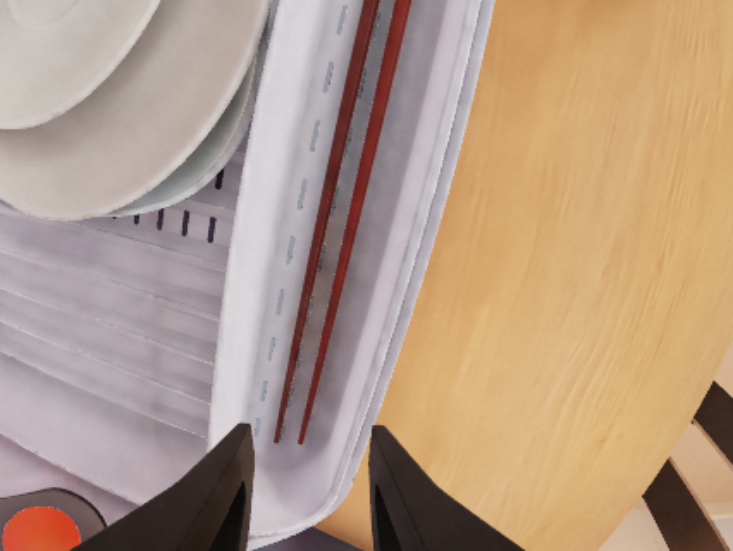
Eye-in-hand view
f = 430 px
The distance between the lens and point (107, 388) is 21.4 centimetres.
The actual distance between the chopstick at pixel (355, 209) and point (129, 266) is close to 11.7 centimetres.
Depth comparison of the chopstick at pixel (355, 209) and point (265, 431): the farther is point (265, 431).
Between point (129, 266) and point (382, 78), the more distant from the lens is point (129, 266).
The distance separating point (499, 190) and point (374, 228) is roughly 7.2 centimetres.
